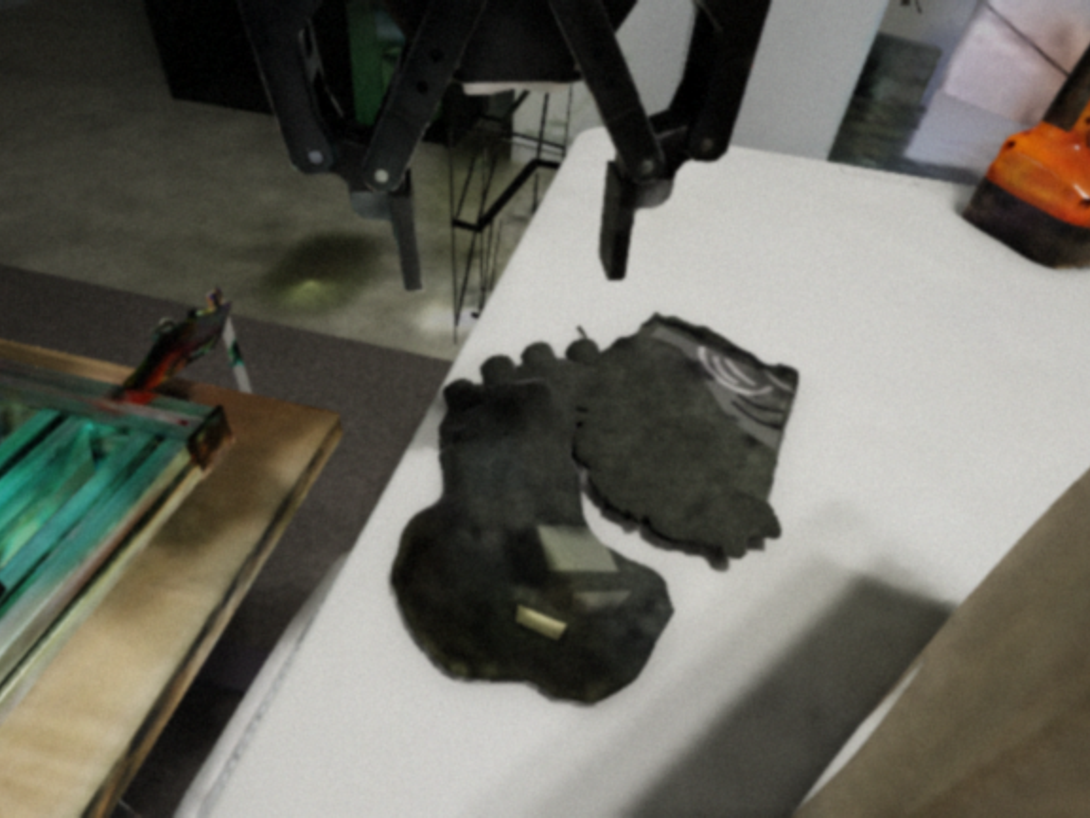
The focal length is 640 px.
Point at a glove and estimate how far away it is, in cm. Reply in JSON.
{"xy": [653, 464], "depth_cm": 31.3}
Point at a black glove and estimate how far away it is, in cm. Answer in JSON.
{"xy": [515, 525], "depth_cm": 27.9}
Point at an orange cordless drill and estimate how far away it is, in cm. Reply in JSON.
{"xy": [1019, 195], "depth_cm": 52.3}
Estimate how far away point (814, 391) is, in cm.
38.3
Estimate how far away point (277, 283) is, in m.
1.910
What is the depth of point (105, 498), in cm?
42.2
